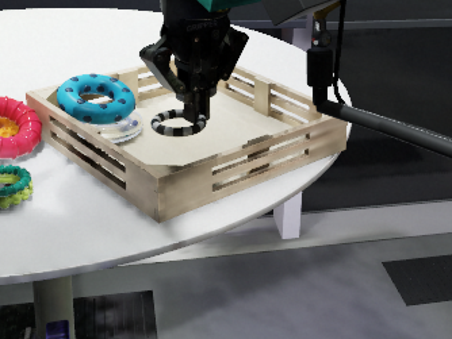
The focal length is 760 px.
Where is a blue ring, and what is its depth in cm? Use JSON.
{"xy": [102, 112], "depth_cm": 93.0}
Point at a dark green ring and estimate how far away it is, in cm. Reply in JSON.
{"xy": [15, 172], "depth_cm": 83.2}
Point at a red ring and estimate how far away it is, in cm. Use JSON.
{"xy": [16, 146], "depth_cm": 88.6}
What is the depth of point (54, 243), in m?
0.740
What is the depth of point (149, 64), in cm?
78.3
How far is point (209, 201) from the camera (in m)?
0.821
